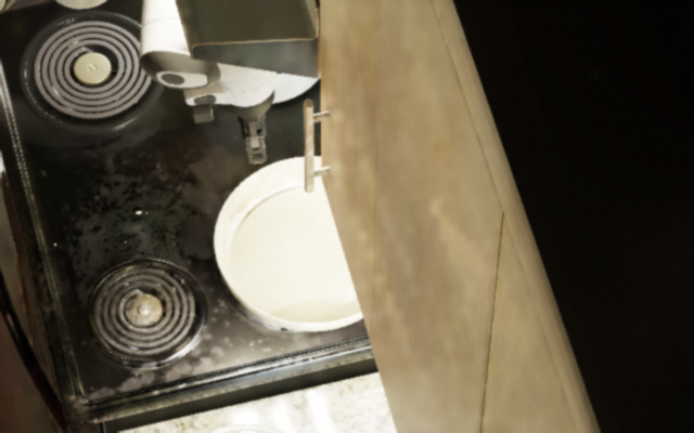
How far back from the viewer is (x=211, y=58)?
11.269ft

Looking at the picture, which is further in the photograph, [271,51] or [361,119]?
[271,51]

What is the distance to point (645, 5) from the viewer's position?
96.81 inches

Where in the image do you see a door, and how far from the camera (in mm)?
[448, 260], 2785 mm

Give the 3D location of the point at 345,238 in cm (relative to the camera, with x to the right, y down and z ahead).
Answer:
(-0.2, 2.8, 351.8)

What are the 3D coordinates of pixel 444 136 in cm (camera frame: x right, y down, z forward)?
(9.2, -7.6, 265.6)

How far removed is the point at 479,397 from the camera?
9.120 ft

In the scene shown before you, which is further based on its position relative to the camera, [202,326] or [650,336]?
[202,326]

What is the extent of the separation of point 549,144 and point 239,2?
1091 mm

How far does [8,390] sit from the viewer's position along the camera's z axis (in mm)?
5065

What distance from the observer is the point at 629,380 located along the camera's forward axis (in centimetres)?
227.0

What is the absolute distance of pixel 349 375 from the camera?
413.9 cm

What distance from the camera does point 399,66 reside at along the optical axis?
9.248 ft

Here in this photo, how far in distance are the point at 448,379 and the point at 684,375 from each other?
699 millimetres

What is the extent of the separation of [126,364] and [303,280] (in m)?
0.288

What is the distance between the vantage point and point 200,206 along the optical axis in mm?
4211

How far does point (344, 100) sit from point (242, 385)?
0.908m

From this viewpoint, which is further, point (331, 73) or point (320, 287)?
point (320, 287)
